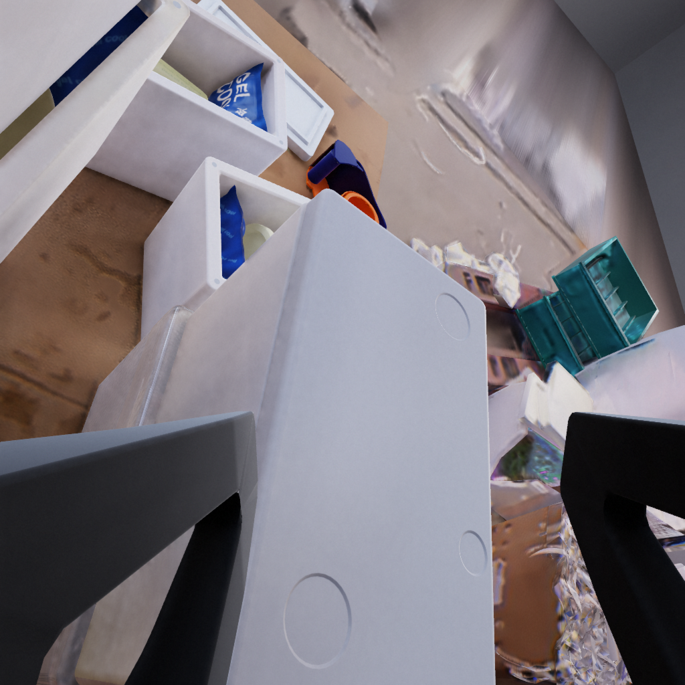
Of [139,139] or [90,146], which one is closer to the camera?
[90,146]

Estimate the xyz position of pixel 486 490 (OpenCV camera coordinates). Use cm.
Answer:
(8.0, 8.2, 32.0)

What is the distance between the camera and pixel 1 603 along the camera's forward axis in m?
0.027

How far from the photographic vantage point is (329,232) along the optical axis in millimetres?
315

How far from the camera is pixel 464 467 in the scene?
0.315 m

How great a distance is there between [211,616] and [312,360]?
205 mm

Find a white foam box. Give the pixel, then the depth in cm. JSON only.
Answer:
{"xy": [213, 379], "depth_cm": 33.0}

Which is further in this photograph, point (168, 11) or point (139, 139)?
point (139, 139)

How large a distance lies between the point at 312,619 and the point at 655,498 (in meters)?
0.185

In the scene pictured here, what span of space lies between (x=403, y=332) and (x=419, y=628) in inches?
5.86

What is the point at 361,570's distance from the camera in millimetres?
244

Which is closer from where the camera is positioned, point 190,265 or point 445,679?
point 445,679

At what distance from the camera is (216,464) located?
6.5 cm

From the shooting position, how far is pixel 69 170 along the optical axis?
1.177 ft

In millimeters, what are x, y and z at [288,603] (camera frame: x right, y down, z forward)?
(-20, 98, 217)

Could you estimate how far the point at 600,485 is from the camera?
0.257 feet

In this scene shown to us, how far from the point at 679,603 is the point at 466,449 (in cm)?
25.7

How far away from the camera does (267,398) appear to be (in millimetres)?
261
